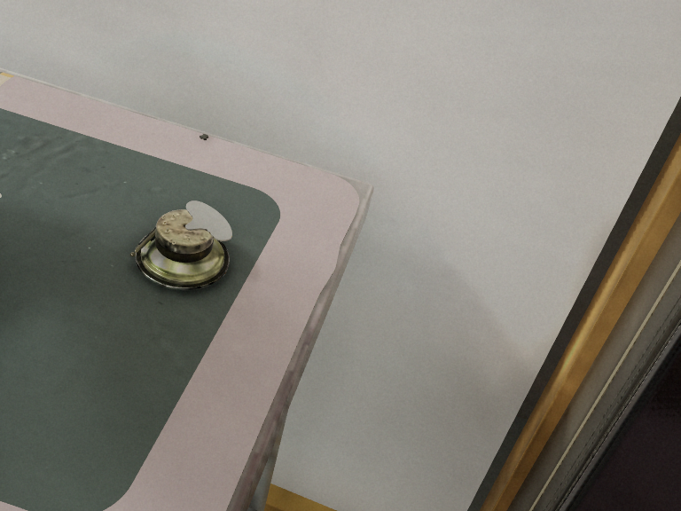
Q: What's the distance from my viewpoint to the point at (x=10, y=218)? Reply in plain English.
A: Looks like 55.6 cm.
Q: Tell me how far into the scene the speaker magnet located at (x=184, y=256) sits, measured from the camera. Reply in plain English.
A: The speaker magnet located at (x=184, y=256) sits about 53.2 cm away.
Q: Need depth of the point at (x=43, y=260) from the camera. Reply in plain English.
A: I'd estimate 53.2 cm.
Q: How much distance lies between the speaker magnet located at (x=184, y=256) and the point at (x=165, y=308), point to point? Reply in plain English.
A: They're about 3.6 cm apart.
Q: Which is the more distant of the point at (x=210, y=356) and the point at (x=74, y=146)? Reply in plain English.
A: the point at (x=74, y=146)
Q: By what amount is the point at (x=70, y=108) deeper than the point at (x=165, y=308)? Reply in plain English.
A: By about 15.0 cm.
